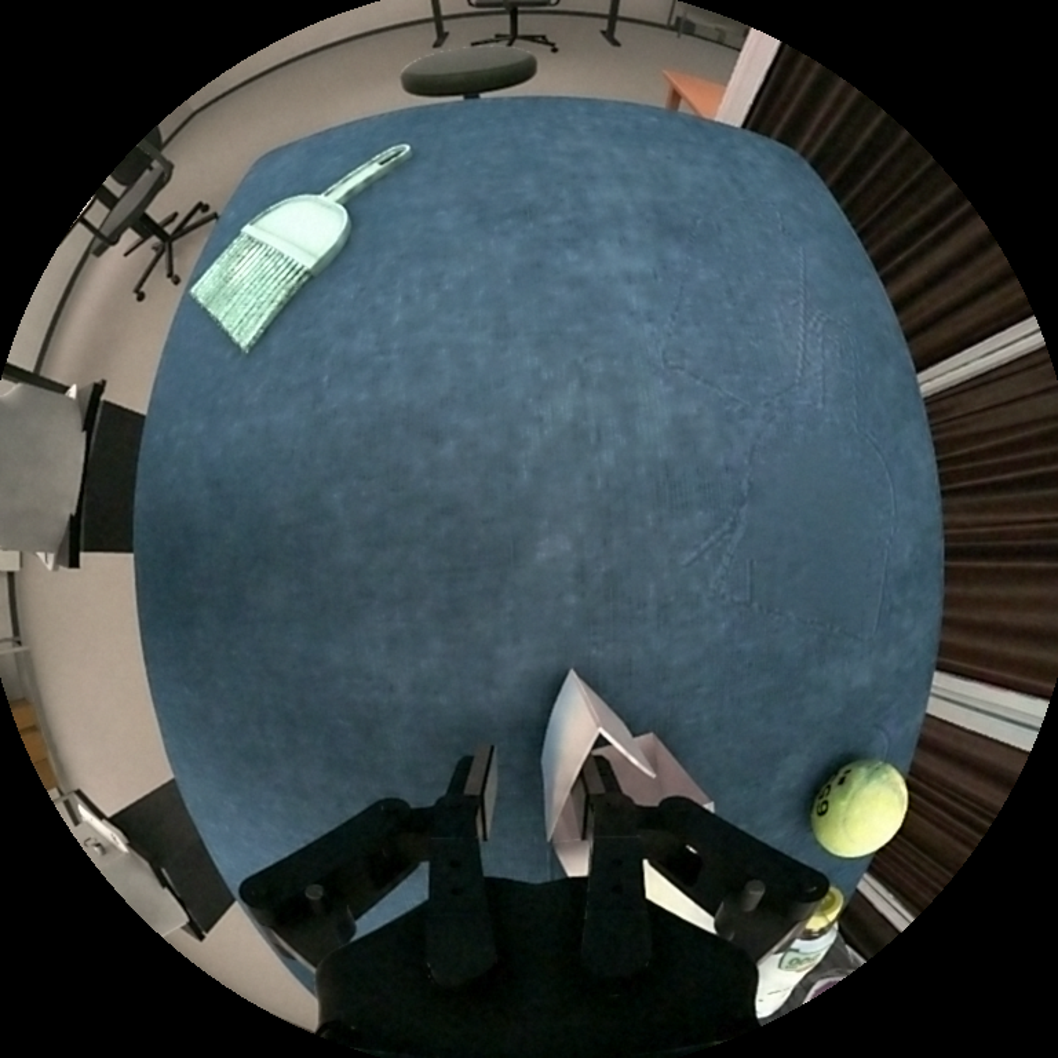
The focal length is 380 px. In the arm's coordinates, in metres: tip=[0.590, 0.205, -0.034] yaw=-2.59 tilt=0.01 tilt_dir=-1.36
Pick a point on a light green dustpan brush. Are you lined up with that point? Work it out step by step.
Light green dustpan brush: at (314, 230)
Spot straight below the gripper: (532, 735)
Error right in the picture: about -0.144 m
Error up in the picture: about 0.296 m
Picture right, in the arm's axes = (cos(yaw), sin(yaw)) = (cos(-2.59), sin(-2.59)) = (-0.852, -0.524)
Picture up, in the arm's axes = (-sin(yaw), cos(yaw)) = (0.524, -0.852)
Move = error right * picture right + error up * picture up = -0.144 * (-0.852, -0.524) + 0.296 * (0.524, -0.852) = (0.278, -0.177) m
Goal = tip + move = (0.590, 0.205) + (0.278, -0.177) = (0.868, 0.028) m
Length of the move = sqrt(0.278^2 + (-0.177)^2) = 0.330 m
Lined up (within 0.02 m)? 0.330 >= 0.02, so no
